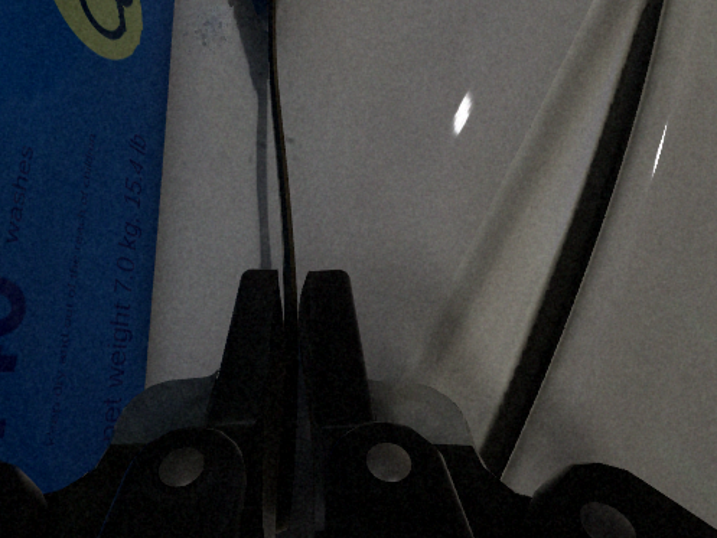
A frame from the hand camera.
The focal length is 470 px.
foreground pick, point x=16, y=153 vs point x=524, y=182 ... Point x=16, y=153.
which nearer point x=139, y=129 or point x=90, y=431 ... Point x=90, y=431.
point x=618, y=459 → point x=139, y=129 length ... 16 centimetres.
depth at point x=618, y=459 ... 12 centimetres.
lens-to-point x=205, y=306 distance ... 13 centimetres.
